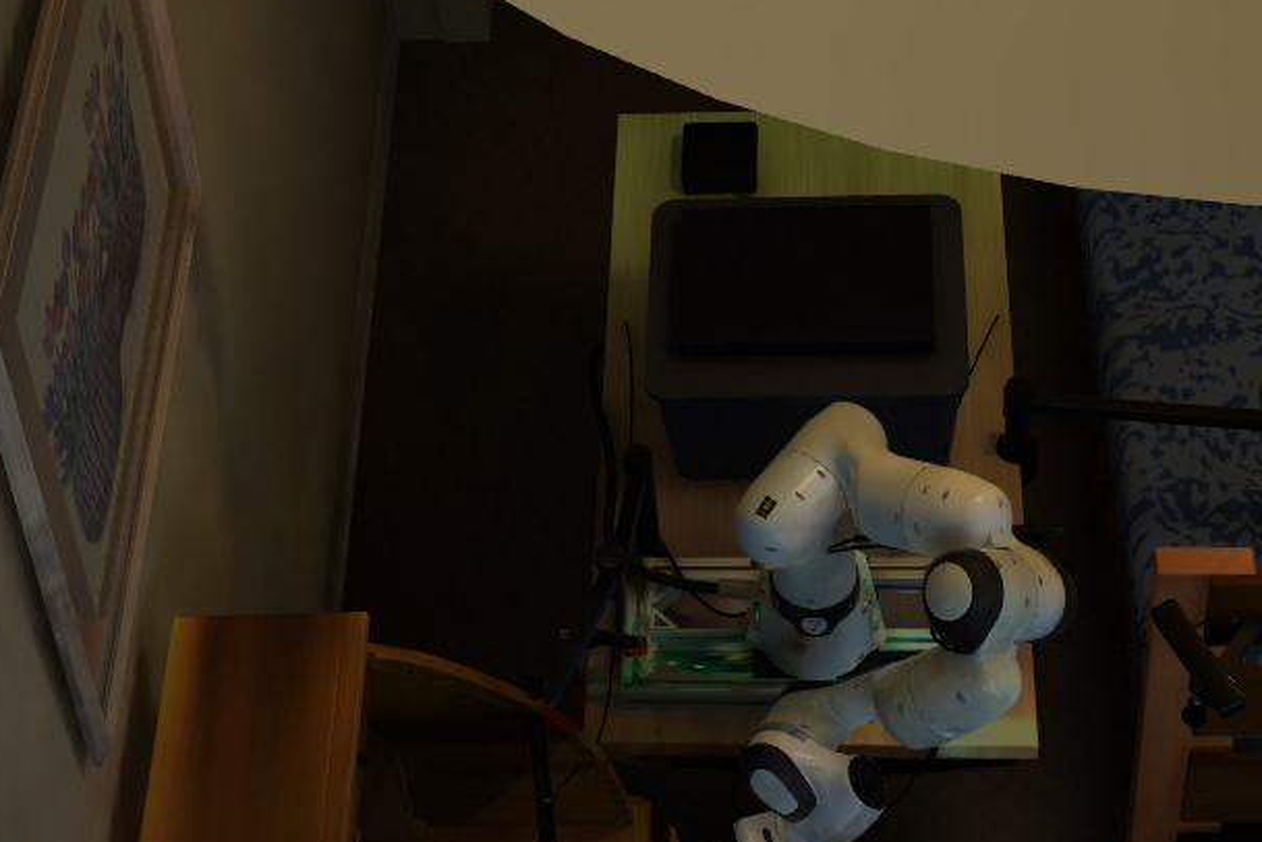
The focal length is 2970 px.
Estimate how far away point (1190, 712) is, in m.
3.753
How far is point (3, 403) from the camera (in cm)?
297.2
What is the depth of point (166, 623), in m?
3.862
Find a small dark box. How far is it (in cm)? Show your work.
Position in the image: (705, 150)
Edges: (681, 158), (758, 158)
Apparent size = 758 - 681 = 77 px
Physical size: about 12.0 cm
Distance = focal length * physical size / apparent size = 2970 * 12.0 / 77 = 462.9 cm
